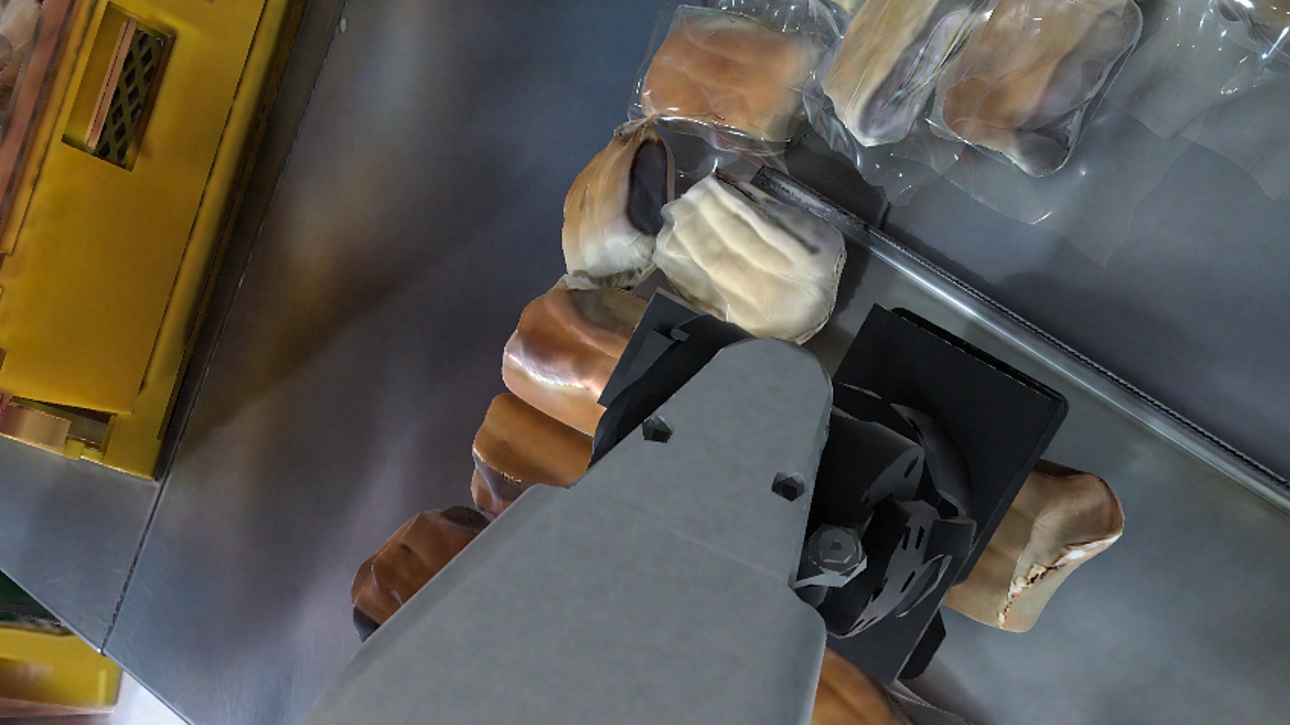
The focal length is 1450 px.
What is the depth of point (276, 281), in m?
1.120
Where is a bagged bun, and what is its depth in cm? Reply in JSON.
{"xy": [856, 121], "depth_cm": 69.2}
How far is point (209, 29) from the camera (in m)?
1.135
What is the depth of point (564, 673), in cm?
27.1
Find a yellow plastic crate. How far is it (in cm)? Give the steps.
Position in the image: (95, 281)
Opposite edges: (16, 174), (229, 242)
Apparent size = sqrt((229 - 16)**2 + (242 - 174)**2) = 224 px
True size ~ 17.7 cm
Distance from the camera = focal length * true size / apparent size = 1450 * 17.7 / 224 = 114.6 cm
